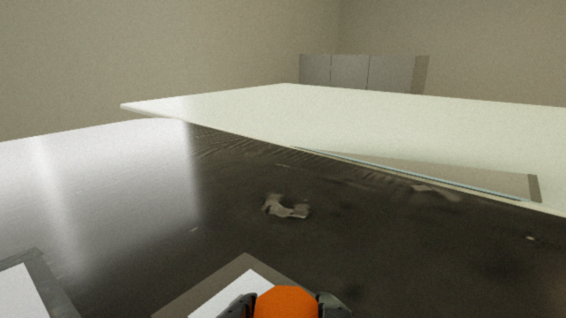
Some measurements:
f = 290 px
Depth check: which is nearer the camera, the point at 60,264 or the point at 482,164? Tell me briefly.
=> The point at 60,264, by the look of it.
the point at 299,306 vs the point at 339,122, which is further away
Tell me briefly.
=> The farther one is the point at 339,122.
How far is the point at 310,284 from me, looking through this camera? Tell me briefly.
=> Estimated at 20.2 centimetres.
